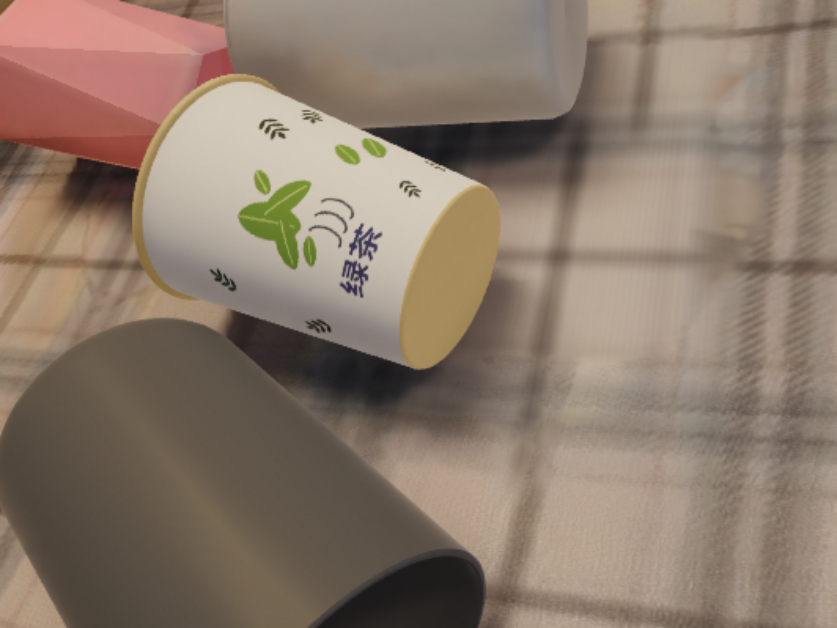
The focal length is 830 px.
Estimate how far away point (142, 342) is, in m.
0.20
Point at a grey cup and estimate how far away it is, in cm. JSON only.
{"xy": [153, 480], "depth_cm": 16.4}
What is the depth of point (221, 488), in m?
0.16
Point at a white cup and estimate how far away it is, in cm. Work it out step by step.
Pixel: (430, 30)
Opposite edges: (223, 22), (588, 4)
Apparent size = sqrt((588 - 223)^2 + (22 - 4)^2) = 365 px
True size: about 11.8 cm
Distance from the camera = focal length * true size / apparent size = 830 * 11.8 / 365 = 26.8 cm
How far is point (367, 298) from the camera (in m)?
0.21
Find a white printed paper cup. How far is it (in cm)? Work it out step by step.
Pixel: (263, 167)
Opposite edges: (146, 153), (476, 311)
Apparent size = sqrt((476 - 146)^2 + (311 - 153)^2) = 366 px
True size: about 10.2 cm
Distance from the camera = focal length * true size / apparent size = 830 * 10.2 / 366 = 23.1 cm
